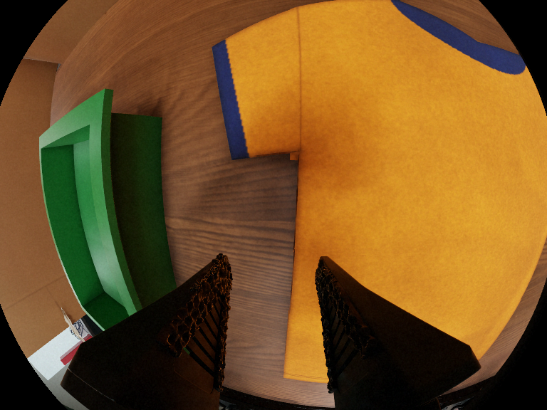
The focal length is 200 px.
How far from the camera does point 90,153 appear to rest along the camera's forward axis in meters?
0.10

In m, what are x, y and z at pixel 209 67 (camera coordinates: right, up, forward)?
(-0.054, 0.116, 0.135)

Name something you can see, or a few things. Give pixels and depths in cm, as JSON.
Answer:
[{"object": "green container", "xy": [92, 173], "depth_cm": 10.2}]

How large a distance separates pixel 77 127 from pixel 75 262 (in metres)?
0.31

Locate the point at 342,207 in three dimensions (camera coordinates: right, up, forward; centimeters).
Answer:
(4.8, -0.2, 13.3)

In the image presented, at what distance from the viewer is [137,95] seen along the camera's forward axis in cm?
16.1

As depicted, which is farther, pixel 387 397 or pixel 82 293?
pixel 82 293

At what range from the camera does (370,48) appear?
9.8cm

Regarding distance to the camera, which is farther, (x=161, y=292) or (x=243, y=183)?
(x=161, y=292)

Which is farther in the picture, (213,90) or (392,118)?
(213,90)

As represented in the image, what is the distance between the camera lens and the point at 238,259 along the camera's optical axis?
6.84 inches

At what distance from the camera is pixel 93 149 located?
0.10 m

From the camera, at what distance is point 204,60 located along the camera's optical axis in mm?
135

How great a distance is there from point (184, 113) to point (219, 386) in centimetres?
19.1

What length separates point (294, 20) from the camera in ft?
0.34

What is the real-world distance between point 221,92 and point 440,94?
16.4 centimetres

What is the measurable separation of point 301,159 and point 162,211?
145mm

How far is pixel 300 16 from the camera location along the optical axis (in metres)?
0.10
